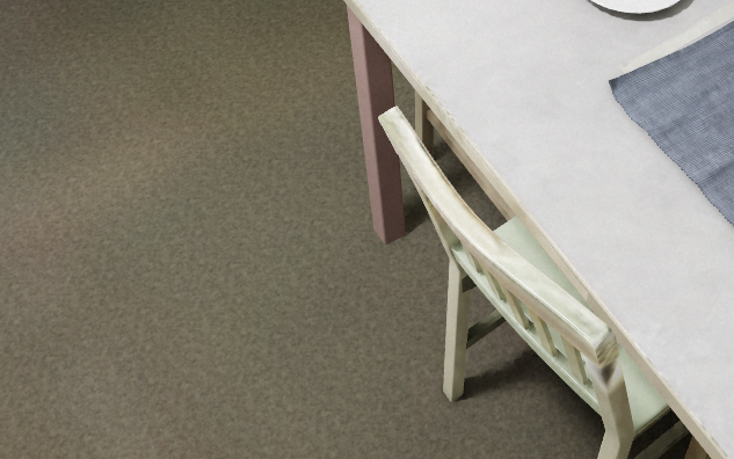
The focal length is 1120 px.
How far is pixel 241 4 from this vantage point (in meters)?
2.85

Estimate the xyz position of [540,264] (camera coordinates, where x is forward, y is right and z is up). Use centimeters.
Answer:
(181.3, 28.3, -5.8)

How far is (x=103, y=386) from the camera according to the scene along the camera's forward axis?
2.26 meters

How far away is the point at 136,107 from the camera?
267.3cm

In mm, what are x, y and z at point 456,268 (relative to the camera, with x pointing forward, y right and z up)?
(1822, 145, -63)

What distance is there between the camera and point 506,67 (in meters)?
1.65

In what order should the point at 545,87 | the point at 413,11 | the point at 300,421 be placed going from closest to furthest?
the point at 545,87 < the point at 413,11 < the point at 300,421

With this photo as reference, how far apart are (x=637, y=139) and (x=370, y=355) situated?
0.88 m

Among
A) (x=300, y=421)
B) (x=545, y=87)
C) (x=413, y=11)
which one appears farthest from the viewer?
(x=300, y=421)

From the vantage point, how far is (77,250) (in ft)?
8.05

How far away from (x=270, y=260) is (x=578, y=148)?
3.267ft

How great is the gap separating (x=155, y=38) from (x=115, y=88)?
0.18 metres

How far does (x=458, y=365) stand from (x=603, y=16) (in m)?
0.72

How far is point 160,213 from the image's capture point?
8.175 ft

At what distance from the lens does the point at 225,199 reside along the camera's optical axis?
2500 mm

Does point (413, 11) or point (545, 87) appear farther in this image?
point (413, 11)

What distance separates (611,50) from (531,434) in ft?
2.67

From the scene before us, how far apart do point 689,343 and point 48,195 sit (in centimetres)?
161.9

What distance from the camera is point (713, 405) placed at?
1323 mm

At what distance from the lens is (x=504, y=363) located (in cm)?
222.0

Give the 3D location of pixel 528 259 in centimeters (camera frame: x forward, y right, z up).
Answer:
(182.1, 26.3, -4.9)

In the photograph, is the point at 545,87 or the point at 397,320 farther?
the point at 397,320
